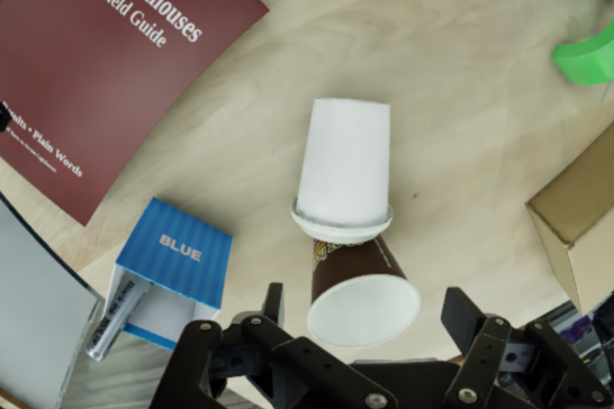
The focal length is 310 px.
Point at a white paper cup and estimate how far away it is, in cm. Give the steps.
Pixel: (359, 162)
Edges: (303, 162), (389, 162)
Size in pixels = 389 - 303 = 86 px
Actual size ≈ 6.0 cm
Depth = focal length × actual size / size in pixels = 310 × 6.0 / 86 = 21.6 cm
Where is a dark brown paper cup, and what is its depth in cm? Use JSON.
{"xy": [340, 311], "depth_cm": 28.1}
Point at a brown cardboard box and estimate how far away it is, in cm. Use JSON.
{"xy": [613, 209], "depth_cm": 21.7}
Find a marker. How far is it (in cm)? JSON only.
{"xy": [113, 317], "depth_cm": 23.0}
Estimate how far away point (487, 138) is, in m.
0.257
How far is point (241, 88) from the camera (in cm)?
21.8
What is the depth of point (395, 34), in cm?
19.8
